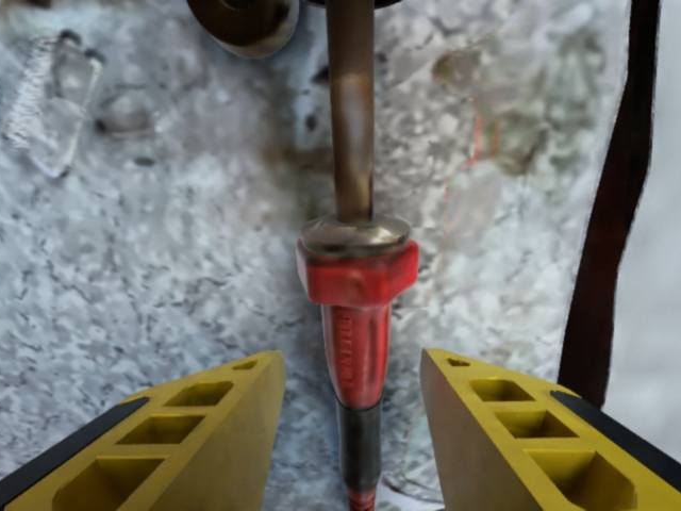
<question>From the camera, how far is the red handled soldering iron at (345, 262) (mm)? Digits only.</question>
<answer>60</answer>
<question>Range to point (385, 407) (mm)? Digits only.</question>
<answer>106</answer>
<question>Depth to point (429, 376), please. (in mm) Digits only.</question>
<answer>81</answer>
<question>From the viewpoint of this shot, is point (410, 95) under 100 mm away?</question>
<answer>yes</answer>
